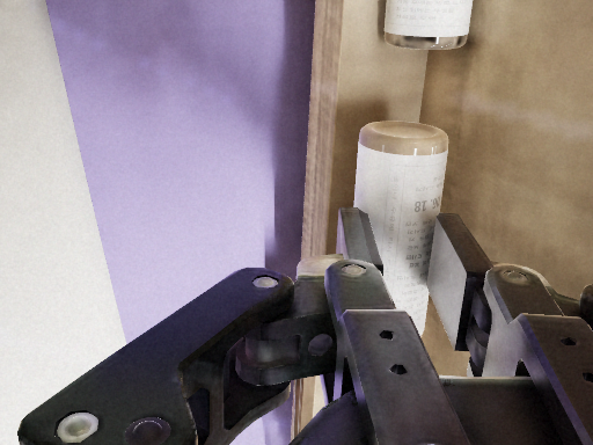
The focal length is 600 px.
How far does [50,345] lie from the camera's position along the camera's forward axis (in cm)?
24.9

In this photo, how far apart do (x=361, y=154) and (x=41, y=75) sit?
12.0cm

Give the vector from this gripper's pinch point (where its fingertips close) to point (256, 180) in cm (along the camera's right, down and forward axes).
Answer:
(-4.3, -2.2, 5.5)

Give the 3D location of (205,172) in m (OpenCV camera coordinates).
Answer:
(-0.034, -0.019, 0.223)

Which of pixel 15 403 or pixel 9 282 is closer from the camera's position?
pixel 9 282

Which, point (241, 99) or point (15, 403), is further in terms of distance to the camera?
point (15, 403)

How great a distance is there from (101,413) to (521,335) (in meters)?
0.07

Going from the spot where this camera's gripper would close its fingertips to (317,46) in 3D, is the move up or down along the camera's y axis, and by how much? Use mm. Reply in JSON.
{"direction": "up", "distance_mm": 59}

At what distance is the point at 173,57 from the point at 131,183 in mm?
49

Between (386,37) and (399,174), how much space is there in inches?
1.79

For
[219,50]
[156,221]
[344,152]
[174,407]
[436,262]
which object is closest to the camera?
[174,407]

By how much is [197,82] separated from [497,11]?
0.10 metres

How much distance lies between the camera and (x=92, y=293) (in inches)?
9.50

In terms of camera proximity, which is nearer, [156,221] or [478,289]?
[478,289]

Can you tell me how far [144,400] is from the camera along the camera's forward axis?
0.279ft

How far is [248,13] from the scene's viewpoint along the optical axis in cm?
20.2

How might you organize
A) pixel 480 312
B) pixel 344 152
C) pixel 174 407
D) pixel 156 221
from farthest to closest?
pixel 156 221 → pixel 344 152 → pixel 480 312 → pixel 174 407

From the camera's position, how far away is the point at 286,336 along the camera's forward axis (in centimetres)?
11.8

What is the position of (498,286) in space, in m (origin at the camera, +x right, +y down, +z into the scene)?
(0.041, 0.013, 0.121)

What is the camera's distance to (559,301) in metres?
0.13

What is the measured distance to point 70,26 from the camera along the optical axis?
0.20 meters

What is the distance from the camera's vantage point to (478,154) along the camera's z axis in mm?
175

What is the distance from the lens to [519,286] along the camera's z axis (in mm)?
121

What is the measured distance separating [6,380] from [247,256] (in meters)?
0.12

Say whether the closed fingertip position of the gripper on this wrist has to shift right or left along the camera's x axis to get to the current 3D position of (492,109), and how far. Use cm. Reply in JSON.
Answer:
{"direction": "right", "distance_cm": 2.7}

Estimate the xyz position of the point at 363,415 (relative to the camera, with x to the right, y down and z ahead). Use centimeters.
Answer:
(0.9, 2.7, 8.4)

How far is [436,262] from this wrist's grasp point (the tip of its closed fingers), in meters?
0.01
